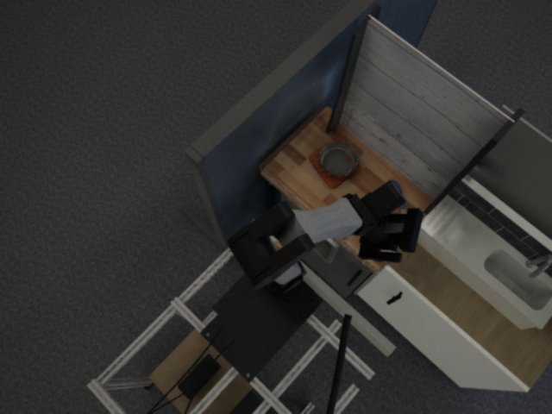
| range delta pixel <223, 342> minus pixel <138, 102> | -0.9 m |
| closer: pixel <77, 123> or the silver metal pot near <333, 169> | the silver metal pot near <333, 169> |
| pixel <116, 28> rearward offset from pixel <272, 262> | 1.4 m |
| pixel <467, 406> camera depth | 1.6 m |
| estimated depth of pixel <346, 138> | 1.3 m |
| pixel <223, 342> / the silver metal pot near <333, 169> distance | 0.5 m |
